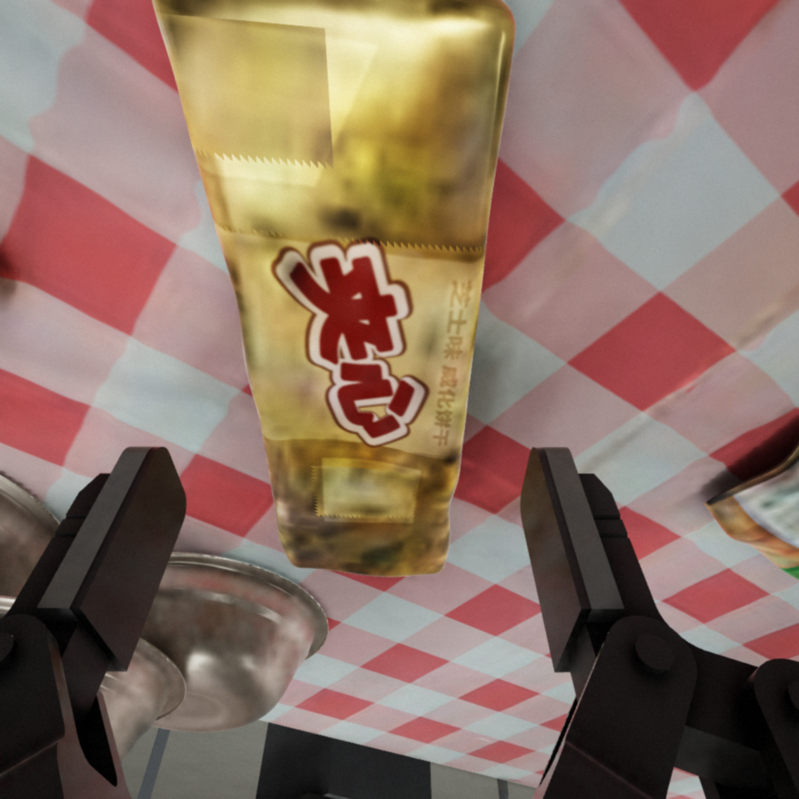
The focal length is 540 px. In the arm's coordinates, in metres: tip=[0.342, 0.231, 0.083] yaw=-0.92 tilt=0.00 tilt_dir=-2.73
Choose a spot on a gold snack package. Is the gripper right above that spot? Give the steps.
Gold snack package: at (291, 104)
Where the gripper would land: (358, 395)
Error right in the picture ≈ -0.008 m
Error up in the picture ≈ 0.067 m
Picture right, in the arm's axes = (cos(yaw), sin(yaw)) = (cos(-0.92), sin(-0.92)) = (0.606, -0.796)
Picture up, in the arm's axes = (-sin(yaw), cos(yaw)) = (0.796, 0.606)
Move = error right × picture right + error up × picture up = -0.008 × (0.606, -0.796) + 0.067 × (0.796, 0.606) = (0.048, 0.047) m
Goal = tip + move = (0.342, 0.231) + (0.048, 0.047) = (0.390, 0.278) m
Distance to move = √(0.048² + 0.047²) = 0.067 m
Lined up (within 0.02 m)? 0.067 ≥ 0.02, so no
